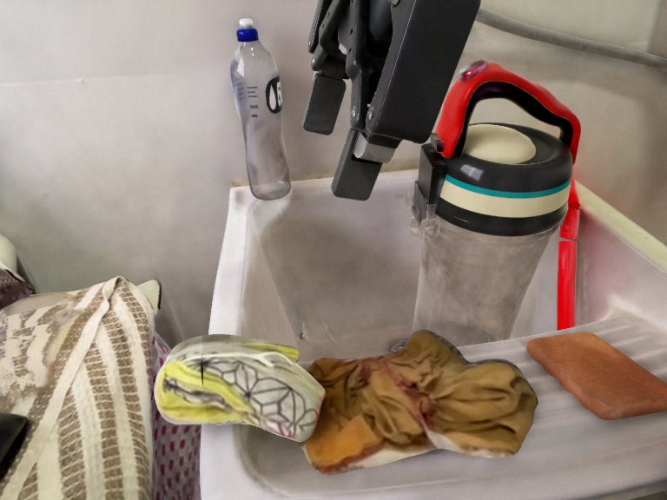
**I want to know how far the canister at <507, 211> is from the camera.**
39.6 cm or so.

**Please report the distance between the lens and the grey hose at <488, 16>.**
Depth: 48.3 cm.

**Compute the depth difference, the clear bottle at <258, 115> minus the brown sponge at <609, 383>.**
About 15.3 cm further away.

